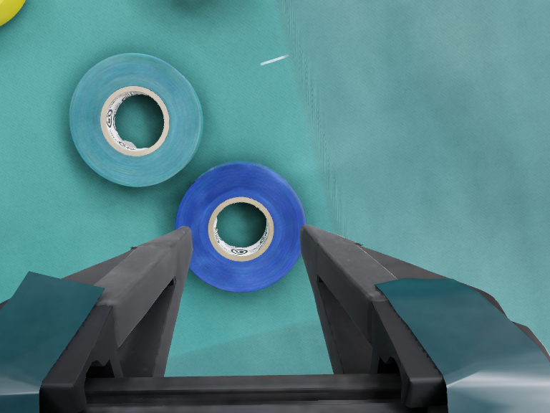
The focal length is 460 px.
How far away from the viewer does pixel column 81, row 70 sit?
=> About 26 centimeters.
Estimate the camera's range to the teal tape roll at column 87, row 102.
=> Roughly 24 centimeters.
Quick one: depth of the blue tape roll at column 273, row 187?
=> 26 centimeters or so.
Estimate how far from the lens pixel column 31, row 79 is.
=> I'd estimate 26 centimeters.
